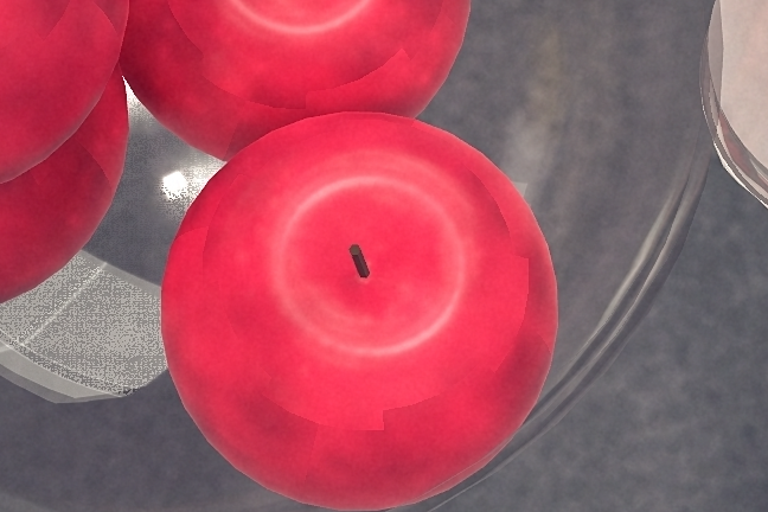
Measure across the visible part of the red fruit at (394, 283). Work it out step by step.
Physical size ≈ 6.7 cm
Edges: (187, 411), (527, 202)
Size in pixels = √((527 − 187)² + (411 − 202)²) = 399 px
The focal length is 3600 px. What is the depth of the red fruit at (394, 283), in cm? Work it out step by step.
Distance = focal length × physical size ÷ size in pixels = 3600 × 6.7 ÷ 399 = 60.5 cm
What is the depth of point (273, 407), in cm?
59.0
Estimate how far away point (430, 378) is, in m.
0.588
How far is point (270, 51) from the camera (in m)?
0.628
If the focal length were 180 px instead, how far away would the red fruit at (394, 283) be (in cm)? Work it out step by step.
Distance = focal length × physical size ÷ size in pixels = 180 × 6.7 ÷ 399 = 3.0 cm
